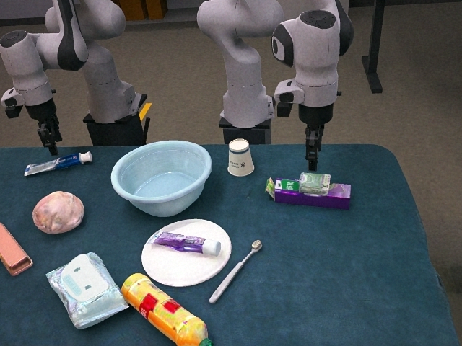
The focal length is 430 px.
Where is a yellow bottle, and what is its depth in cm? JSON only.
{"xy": [155, 305], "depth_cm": 82.4}
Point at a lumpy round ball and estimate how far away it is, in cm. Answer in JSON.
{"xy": [66, 214], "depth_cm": 106.6}
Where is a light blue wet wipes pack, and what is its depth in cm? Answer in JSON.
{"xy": [89, 305], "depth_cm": 83.6}
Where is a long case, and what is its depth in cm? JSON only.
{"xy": [13, 257], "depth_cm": 100.5}
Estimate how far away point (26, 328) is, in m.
0.878
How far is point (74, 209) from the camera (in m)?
1.083
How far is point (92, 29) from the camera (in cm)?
132.6
